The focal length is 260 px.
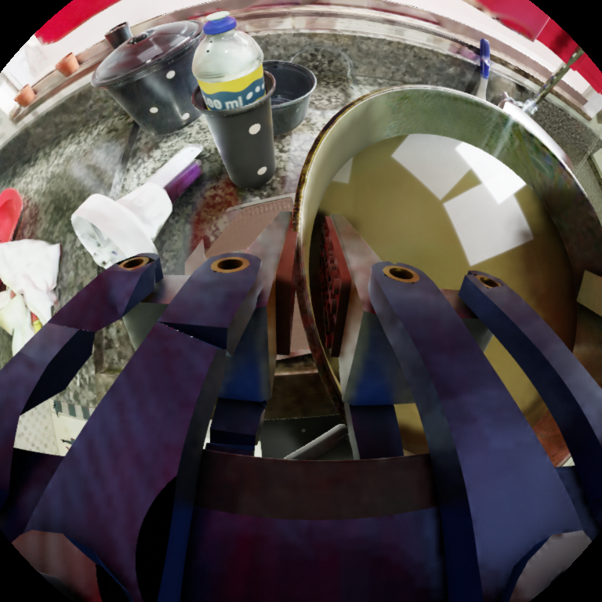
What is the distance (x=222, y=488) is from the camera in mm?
16

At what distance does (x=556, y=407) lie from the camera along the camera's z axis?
0.018m

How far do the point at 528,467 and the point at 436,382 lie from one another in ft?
0.038

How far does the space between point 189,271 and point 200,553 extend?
321 mm

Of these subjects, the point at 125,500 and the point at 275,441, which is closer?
the point at 125,500

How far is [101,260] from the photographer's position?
0.224 meters

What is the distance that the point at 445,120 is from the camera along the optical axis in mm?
111

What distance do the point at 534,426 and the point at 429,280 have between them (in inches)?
5.93

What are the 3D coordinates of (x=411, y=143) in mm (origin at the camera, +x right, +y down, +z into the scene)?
(64, -91, 122)

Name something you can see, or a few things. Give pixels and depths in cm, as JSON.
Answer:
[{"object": "clear plastic bottle", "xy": [234, 61], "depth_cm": 13.3}, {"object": "tap", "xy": [527, 111], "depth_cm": 29.8}, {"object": "black dotted holder", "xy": [247, 138], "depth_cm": 22.2}, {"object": "black domed lid", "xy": [175, 42], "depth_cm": 18.6}]

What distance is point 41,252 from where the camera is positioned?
269 millimetres

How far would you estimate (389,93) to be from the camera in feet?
0.291

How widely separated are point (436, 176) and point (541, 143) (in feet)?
0.282

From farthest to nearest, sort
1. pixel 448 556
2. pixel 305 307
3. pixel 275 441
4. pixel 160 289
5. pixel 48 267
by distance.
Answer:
pixel 275 441
pixel 48 267
pixel 305 307
pixel 160 289
pixel 448 556

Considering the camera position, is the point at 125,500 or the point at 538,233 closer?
the point at 125,500

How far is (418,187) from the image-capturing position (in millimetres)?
116

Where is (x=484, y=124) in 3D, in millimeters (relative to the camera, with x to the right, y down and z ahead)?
(112, -108, 105)

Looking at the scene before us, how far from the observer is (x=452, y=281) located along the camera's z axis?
0.108 metres
